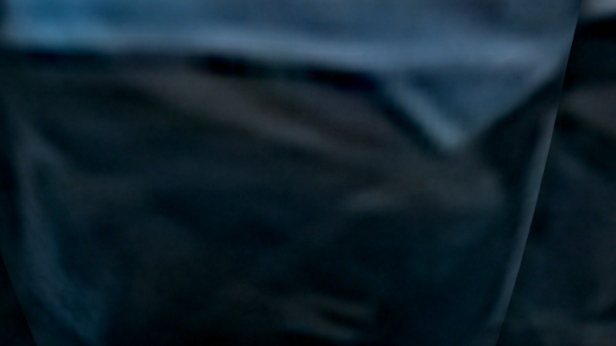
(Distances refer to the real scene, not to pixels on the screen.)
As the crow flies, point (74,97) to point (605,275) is 5.8 cm.
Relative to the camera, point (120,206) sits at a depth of 6.9 cm.
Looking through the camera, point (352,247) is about 7.1 cm away.
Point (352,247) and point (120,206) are 2.2 cm apart.
